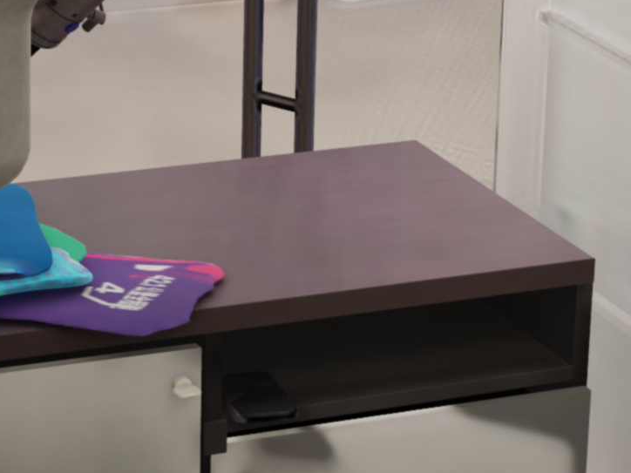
Please tell me the depth of the black rounded slab @ (254, 395) as seen from the camera. Report lengths in feet. Format: JSON
=> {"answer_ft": 9}
What distance separates the surface at (145, 272) from the camera (feet)? Format: JSON
=> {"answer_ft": 9}
How far back from the lens is the surface at (21, 254) (feet)? Format: JSON
=> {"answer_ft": 9}
i need the depth for the surface at (123, 269)
Report lengths in feet. Format: JSON
=> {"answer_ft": 9}
is the surface at (20, 448) closer than 20 feet to the camera
Format: JSON
=> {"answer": true}
what is distance of the surface at (576, 424) to the camera
Report lengths in feet. Format: JSON
=> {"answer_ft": 10}
